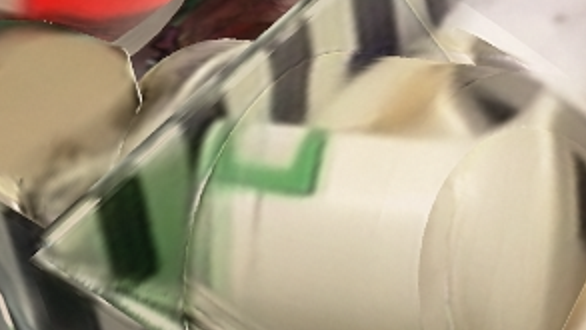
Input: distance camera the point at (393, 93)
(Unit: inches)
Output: Approx. 16.6 inches.
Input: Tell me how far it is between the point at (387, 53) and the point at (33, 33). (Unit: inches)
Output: Approx. 2.0 inches.
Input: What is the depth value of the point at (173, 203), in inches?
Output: Approx. 17.1 inches.
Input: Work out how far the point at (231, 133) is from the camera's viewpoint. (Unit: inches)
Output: Approx. 17.2 inches.
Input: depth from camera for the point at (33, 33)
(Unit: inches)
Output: Approx. 18.0 inches.
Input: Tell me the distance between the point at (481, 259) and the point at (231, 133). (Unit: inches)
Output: Approx. 1.9 inches.
